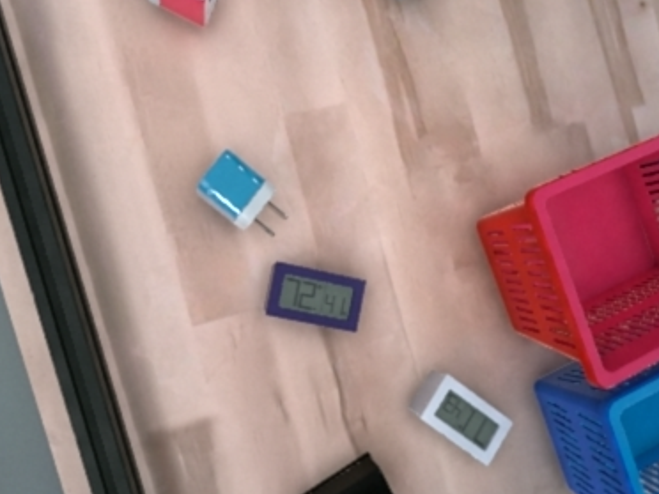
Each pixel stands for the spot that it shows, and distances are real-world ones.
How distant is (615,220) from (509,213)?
125mm

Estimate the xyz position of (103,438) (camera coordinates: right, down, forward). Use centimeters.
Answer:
(-12.0, 10.1, 14.1)

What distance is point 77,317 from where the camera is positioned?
0.139 metres

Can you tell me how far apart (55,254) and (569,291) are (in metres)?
0.267

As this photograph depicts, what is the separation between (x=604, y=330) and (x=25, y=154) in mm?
350

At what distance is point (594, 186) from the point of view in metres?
0.302

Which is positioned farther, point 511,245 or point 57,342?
point 511,245

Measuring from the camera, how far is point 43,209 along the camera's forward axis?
0.136m

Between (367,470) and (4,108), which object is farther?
(367,470)

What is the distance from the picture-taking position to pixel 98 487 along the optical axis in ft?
0.453

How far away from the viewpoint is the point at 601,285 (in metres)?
0.300

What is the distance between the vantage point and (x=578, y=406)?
0.239 metres

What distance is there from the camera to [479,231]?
0.258m

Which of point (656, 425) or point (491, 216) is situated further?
point (656, 425)

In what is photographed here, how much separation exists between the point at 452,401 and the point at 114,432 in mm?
203

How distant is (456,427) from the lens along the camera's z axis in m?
0.232

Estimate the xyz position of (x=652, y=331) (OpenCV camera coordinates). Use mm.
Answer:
(171, 51, 244)
